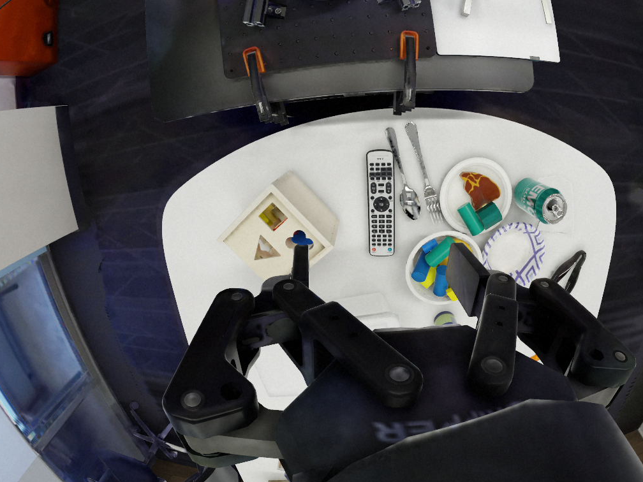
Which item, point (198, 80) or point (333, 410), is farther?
point (198, 80)

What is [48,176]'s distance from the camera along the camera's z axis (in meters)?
1.280

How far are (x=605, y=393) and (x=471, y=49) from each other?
1.507 ft

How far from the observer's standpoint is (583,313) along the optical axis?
3.66 inches

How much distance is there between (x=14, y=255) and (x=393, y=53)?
1672 mm

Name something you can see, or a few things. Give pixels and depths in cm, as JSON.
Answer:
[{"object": "dark green prism block", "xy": [487, 215], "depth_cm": 57.0}, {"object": "green soda can", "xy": [553, 208], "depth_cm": 47.3}, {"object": "wooden shape sorter cube", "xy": [278, 192], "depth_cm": 49.7}, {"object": "black silver remote", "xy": [380, 178], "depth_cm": 59.1}]

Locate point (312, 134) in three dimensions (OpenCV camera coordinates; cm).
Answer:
(-1.7, -19.8, 59.7)

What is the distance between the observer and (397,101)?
0.467 m

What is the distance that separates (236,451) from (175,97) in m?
0.523

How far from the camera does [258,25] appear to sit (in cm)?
39.9

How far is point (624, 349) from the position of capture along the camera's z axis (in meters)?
0.072

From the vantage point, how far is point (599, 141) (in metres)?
1.139

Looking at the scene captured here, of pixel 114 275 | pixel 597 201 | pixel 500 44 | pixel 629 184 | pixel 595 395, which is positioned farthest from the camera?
pixel 114 275

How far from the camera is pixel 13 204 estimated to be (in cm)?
105.8

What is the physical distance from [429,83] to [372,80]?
0.080m

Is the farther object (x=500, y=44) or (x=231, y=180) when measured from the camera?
(x=231, y=180)

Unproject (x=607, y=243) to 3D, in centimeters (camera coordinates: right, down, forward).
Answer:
(68.3, 0.6, 58.9)

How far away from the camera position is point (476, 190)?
0.580 metres
